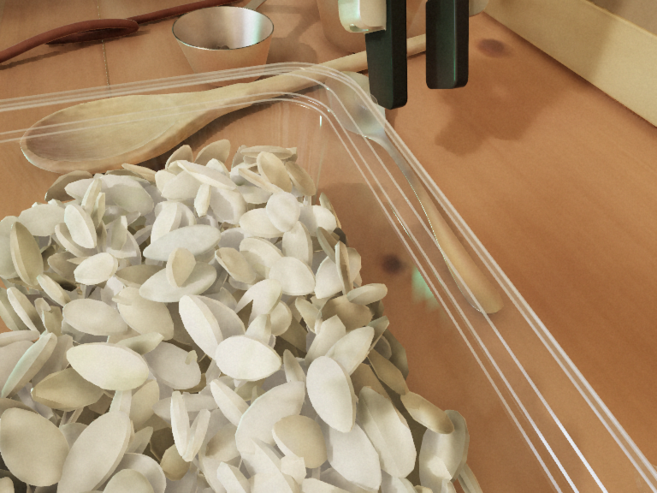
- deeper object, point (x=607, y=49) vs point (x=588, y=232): point (x=607, y=49)
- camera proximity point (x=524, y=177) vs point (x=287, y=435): point (x=287, y=435)
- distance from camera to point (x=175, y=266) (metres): 0.102
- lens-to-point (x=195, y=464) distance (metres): 0.092
